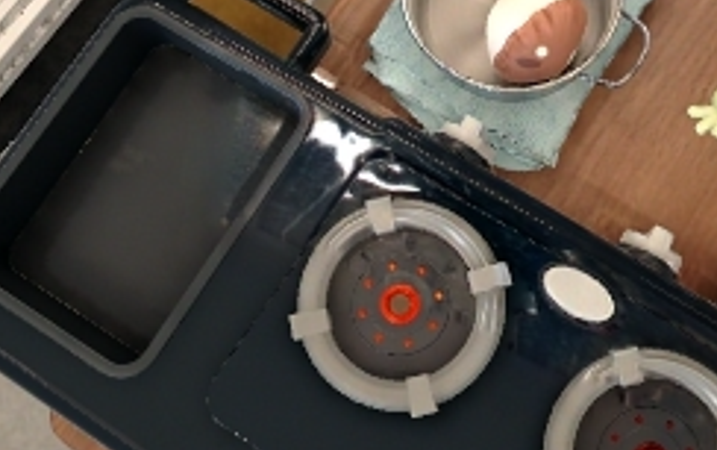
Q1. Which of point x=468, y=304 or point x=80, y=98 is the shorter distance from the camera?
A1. point x=468, y=304

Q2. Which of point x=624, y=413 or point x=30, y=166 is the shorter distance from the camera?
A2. point x=624, y=413

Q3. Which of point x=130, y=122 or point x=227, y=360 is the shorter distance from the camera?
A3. point x=227, y=360

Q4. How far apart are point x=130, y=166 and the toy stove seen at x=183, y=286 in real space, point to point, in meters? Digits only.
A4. 0.061

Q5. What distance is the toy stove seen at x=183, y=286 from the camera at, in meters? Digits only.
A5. 0.370

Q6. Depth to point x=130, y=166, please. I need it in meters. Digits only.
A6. 0.381

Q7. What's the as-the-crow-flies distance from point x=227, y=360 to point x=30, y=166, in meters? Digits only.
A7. 0.122

